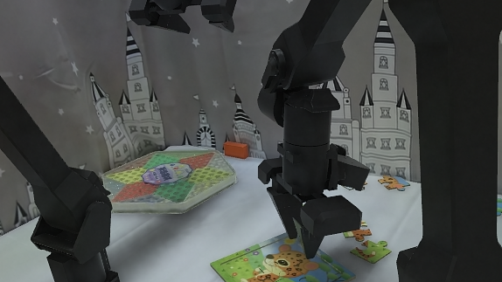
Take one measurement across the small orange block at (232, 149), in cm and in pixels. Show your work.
Physical span ≈ 5.9 cm
Endpoints: (223, 148), (248, 152)
Span in the image = √((248 - 223)² + (152 - 148)²) = 25 px
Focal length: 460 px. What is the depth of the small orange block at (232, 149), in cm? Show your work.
Distance = focal length · physical span / span in the image = 460 · 5.9 / 25 = 108.6 cm
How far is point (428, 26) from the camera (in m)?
0.286
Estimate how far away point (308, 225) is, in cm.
52.2
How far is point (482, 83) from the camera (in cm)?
29.4
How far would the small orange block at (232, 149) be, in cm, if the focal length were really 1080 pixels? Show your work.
Distance = focal length · physical span / span in the image = 1080 · 5.9 / 25 = 254.9 cm
